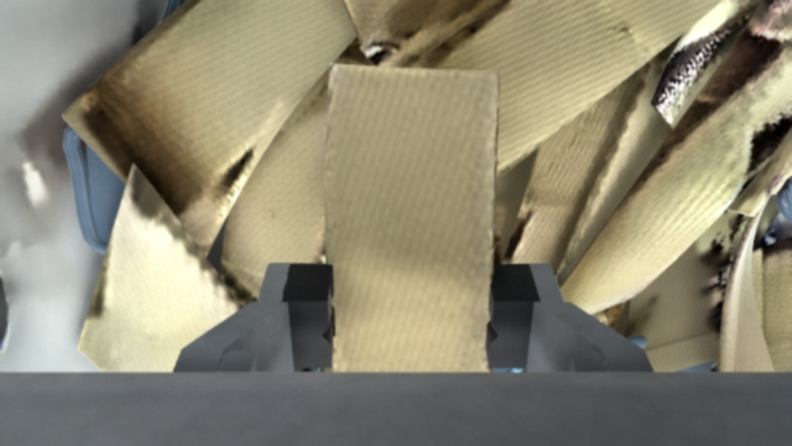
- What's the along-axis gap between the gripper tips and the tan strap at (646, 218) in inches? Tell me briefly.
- Roughly 1.5 inches ahead of the tips.
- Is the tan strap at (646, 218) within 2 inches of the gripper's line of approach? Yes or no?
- No.
